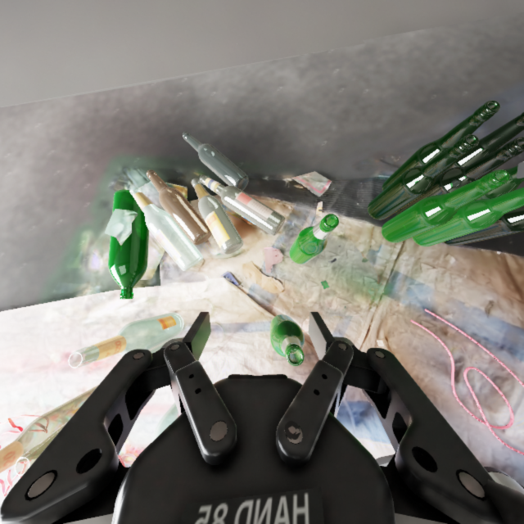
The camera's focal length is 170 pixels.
Euclidean distance the brown bottle seen at <187, 221> to the green glass bottle seen at <300, 249> (millimeters) = 329
grip width for the clear bottle seen at <169, 233> (millimeters) = 70
the green glass bottle seen at <300, 249>/the brown bottle seen at <187, 221> closer to camera = green glass bottle
depth to the clear bottle seen at <169, 233> (millimeters) = 462
